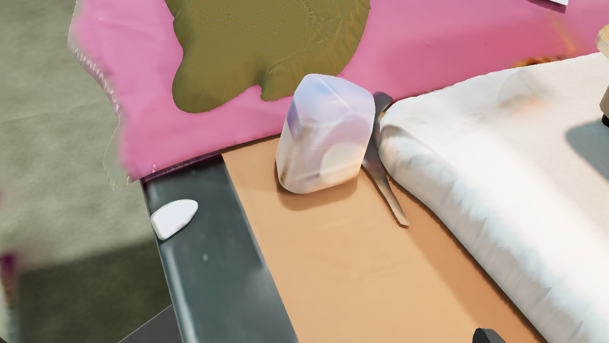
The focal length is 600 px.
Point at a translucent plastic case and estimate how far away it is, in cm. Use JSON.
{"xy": [296, 165], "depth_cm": 36.4}
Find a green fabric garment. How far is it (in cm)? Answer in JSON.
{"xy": [281, 27], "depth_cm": 48.0}
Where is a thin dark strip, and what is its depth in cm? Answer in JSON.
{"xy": [377, 167], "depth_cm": 38.5}
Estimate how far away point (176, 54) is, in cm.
47.5
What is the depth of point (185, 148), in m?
0.398
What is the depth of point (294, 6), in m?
0.502
